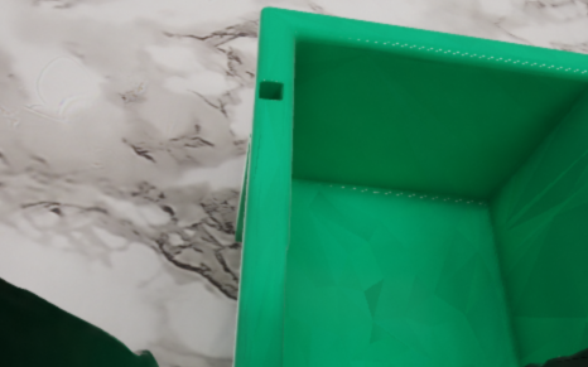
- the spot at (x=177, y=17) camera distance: 28.6 cm
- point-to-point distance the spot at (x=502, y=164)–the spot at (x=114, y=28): 18.2 cm
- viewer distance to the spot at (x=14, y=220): 21.5 cm
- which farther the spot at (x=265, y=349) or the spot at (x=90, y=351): the spot at (x=265, y=349)
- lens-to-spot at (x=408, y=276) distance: 22.7 cm
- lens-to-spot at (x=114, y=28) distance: 27.5 cm
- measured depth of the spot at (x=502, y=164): 23.0 cm
